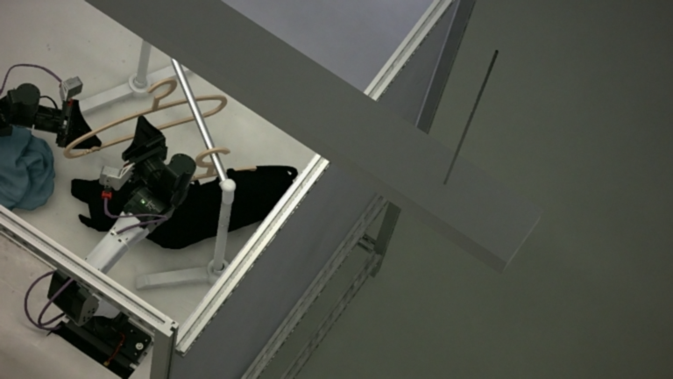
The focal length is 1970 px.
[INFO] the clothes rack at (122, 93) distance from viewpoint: 4.75 m
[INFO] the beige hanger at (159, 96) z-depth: 4.41 m
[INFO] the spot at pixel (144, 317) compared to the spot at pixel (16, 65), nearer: the spot at pixel (144, 317)
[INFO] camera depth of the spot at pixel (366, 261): 5.33 m
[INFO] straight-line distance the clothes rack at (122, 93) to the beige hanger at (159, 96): 0.36 m
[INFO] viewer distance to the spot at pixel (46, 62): 4.79 m
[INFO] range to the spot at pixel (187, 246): 4.62 m
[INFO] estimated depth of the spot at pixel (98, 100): 4.73 m
